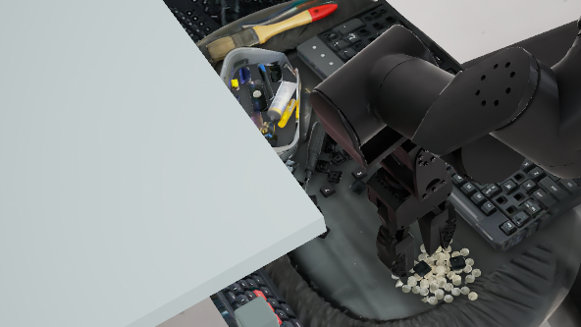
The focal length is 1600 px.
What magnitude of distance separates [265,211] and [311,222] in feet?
0.127

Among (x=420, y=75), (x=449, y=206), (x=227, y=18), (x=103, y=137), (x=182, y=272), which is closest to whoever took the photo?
(x=182, y=272)

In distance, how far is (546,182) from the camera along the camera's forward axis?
1954 millimetres

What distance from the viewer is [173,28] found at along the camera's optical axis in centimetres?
137.6

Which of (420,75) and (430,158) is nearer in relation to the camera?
(420,75)

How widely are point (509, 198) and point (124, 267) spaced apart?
0.824 metres

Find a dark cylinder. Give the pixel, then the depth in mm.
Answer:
(256, 85), 2128 mm

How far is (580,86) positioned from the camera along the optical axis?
1356 millimetres

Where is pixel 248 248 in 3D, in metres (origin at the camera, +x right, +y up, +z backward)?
(-0.032, -0.066, -1.226)

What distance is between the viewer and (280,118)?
2.100 meters

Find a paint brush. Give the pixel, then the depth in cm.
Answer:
(245, 39), 218.3 cm

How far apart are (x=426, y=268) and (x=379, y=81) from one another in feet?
1.332

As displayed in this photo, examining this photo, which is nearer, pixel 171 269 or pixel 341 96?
pixel 171 269

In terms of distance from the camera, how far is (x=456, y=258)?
1911 mm

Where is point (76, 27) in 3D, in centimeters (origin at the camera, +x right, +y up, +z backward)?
(-18.7, 11.8, -139.4)

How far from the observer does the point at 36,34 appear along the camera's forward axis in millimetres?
1396

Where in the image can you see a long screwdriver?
(317, 131)

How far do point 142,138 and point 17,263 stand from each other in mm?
147

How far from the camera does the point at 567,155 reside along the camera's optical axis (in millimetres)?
1393

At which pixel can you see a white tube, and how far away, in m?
[282,104], 2.098 m

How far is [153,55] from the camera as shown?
4.466ft
